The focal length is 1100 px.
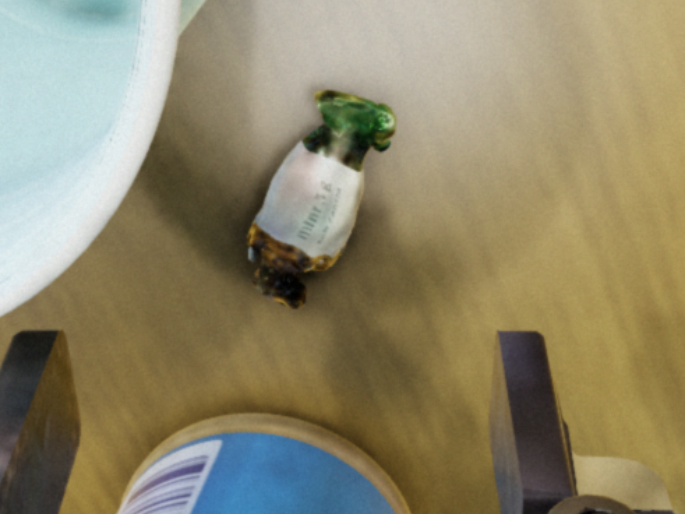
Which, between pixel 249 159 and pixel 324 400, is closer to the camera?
pixel 249 159

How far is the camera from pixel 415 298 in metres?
0.25

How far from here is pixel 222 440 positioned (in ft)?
0.83

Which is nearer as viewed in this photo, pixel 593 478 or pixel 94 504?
pixel 593 478

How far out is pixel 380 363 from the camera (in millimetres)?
256

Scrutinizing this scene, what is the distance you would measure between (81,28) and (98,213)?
0.380 ft

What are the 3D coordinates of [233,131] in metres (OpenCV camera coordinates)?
(-0.024, -0.027, 0.239)

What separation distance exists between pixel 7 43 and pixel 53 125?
0.04 m

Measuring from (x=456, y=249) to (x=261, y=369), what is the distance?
2.21 inches

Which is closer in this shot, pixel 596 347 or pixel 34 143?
pixel 34 143

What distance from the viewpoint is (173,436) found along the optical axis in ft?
0.86

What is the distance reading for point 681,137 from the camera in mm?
225

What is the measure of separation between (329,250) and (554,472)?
0.10 meters

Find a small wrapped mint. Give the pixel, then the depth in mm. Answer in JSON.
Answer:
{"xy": [299, 200], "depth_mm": 224}

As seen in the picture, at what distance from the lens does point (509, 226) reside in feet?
0.78

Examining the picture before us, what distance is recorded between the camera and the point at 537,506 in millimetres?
134

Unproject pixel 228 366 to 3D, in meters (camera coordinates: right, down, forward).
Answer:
(-0.027, 0.026, 0.262)

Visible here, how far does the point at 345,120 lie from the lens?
22.6 cm
